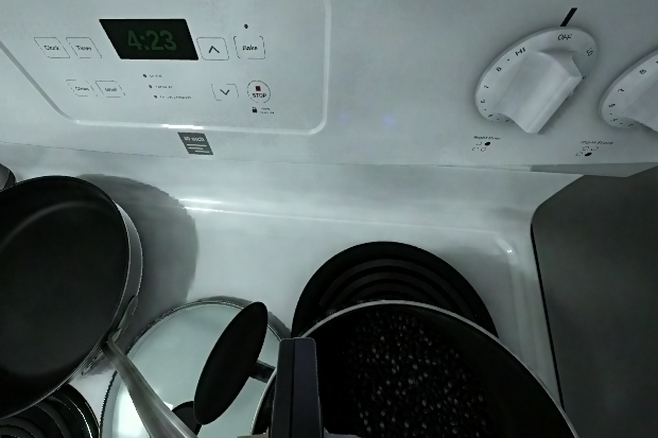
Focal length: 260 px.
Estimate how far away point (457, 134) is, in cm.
18.9
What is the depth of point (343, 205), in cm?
34.5
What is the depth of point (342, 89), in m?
0.174
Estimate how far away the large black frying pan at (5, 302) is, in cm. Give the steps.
True size ≈ 26.5 cm
Edge pixels: (46, 397), (61, 176)
Size in the image = √((61 - 46)² + (397 - 176)²) = 222 px
Depth = focal length × true size / size in the image = 260 × 26.5 / 222 = 31.0 cm
